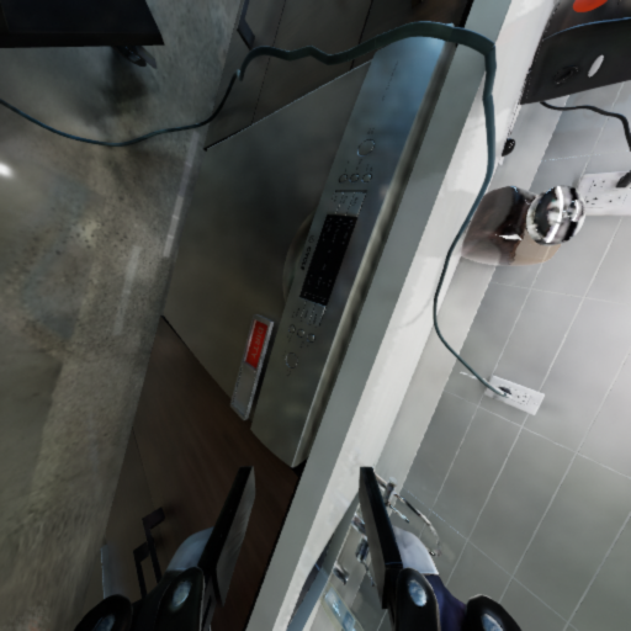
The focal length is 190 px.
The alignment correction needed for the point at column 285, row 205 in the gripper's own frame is 1.9 inches left and 9.5 inches up.
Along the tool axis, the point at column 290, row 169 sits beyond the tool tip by 11.0 inches.
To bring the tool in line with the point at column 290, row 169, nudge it left.
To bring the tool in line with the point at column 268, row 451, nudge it left.
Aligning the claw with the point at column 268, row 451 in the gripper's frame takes 3.0 inches left and 6.8 inches down.
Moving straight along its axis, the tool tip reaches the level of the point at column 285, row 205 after 10.3 inches.
